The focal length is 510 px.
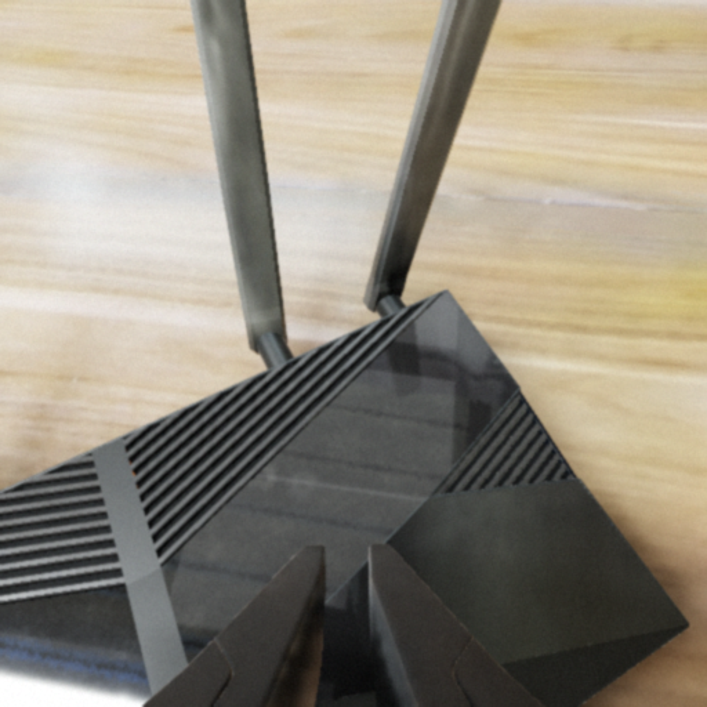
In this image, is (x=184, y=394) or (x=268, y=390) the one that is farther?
(x=184, y=394)

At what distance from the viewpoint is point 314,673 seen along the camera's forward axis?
8.3 centimetres

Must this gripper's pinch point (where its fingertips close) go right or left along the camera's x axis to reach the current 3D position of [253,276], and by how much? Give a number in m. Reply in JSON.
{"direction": "left", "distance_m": 0.034}

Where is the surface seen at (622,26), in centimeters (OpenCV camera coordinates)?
(18.9, -23.0, 35.6)

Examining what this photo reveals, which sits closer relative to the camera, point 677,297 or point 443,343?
point 443,343

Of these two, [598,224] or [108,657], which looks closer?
[108,657]

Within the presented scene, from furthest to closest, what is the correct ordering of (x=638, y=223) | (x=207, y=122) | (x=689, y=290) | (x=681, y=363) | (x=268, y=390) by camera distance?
(x=207, y=122) > (x=638, y=223) > (x=689, y=290) > (x=681, y=363) > (x=268, y=390)

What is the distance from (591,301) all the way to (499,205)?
72mm

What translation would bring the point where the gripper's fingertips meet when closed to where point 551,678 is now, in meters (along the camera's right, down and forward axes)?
(0.054, 0.043, 0.032)

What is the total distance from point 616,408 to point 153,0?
0.446 m

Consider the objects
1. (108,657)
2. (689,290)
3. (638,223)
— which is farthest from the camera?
(638,223)

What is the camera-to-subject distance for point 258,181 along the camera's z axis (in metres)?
0.170

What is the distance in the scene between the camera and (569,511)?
0.510ft

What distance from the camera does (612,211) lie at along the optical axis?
260 mm

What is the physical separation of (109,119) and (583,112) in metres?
0.292

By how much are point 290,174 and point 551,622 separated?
9.60 inches

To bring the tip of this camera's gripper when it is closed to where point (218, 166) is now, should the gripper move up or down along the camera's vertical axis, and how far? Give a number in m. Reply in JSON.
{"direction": "up", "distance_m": 0.105}

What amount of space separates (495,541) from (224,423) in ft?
0.303

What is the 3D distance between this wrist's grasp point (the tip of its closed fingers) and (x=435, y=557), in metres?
0.052

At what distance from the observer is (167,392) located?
0.213m

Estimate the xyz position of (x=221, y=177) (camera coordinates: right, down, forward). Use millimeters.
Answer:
(-44, -58, 167)

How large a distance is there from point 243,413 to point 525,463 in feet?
0.306

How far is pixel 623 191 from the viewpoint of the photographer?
0.880 ft

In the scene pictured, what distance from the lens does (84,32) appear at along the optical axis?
377 mm

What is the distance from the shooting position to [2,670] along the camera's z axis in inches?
5.19

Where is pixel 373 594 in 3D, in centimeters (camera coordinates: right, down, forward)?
(0.3, 4.0, 8.5)

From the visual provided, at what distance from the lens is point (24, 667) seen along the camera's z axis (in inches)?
5.20
